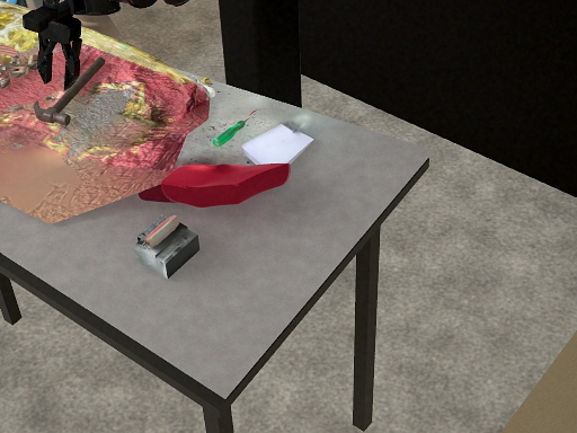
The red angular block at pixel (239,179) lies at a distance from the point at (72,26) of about 0.55 meters.
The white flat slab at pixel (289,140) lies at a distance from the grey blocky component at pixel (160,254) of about 0.46 meters.
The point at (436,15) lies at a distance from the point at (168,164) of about 1.55 meters.
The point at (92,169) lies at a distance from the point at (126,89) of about 0.30 meters.
